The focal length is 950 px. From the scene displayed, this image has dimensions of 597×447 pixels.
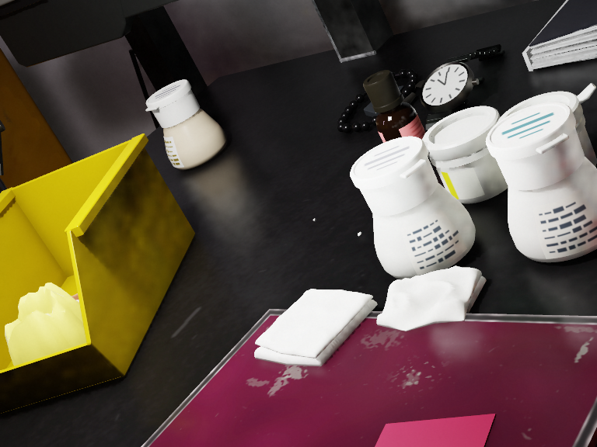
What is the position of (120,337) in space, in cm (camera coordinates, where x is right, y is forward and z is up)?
(-9.7, 51.8, -6.3)

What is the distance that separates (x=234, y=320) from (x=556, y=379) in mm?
208

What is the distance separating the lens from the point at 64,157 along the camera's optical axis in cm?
96.5

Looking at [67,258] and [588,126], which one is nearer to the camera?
[588,126]

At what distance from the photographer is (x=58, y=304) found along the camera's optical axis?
1.743 feet

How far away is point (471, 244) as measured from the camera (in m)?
0.456

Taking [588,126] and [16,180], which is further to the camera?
[16,180]

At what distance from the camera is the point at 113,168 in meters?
0.569

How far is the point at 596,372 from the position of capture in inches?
13.35

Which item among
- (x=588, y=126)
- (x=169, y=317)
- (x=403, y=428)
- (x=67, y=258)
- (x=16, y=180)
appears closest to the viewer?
(x=403, y=428)

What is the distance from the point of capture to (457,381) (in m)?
0.371

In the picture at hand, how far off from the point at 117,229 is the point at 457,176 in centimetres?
19.9

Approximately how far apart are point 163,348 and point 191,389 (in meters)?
0.058

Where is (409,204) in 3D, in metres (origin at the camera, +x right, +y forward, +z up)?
(0.052, 0.442, 0.009)

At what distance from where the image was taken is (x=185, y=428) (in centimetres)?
43.1

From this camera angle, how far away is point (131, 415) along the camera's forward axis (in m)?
0.473

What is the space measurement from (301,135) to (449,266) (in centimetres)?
28.6
